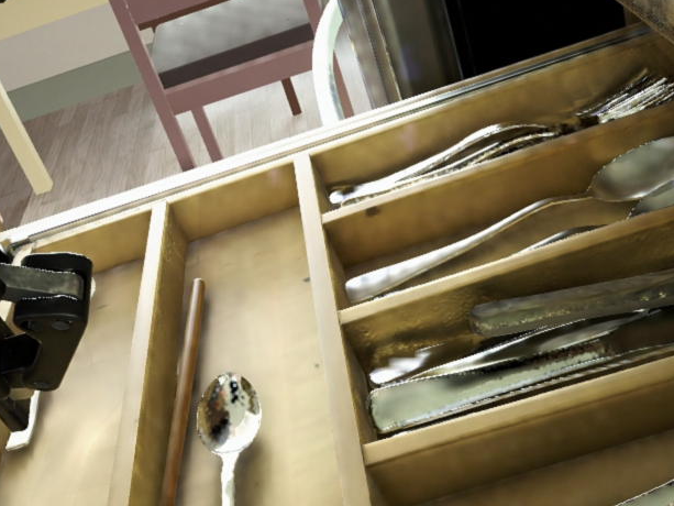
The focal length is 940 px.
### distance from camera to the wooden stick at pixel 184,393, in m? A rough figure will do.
0.47

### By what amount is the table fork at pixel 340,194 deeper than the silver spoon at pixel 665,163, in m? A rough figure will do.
0.09

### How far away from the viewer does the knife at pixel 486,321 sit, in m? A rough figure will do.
0.42

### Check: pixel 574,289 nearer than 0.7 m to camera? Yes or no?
yes

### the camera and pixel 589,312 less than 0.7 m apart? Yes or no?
yes

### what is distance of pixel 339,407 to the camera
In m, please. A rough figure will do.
0.39

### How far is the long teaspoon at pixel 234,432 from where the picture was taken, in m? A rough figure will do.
0.44

